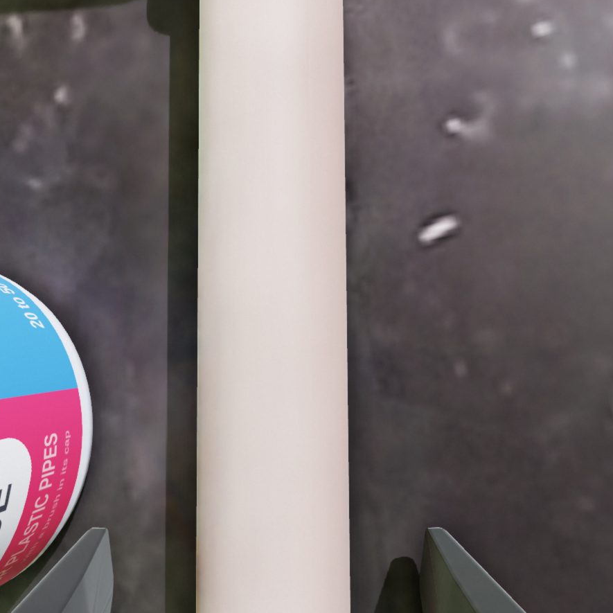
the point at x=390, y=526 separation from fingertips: 2.5 centimeters
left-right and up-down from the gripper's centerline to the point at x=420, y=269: 3.0 centimeters right; 4.0 centimeters up
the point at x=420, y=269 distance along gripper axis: 3.2 centimeters
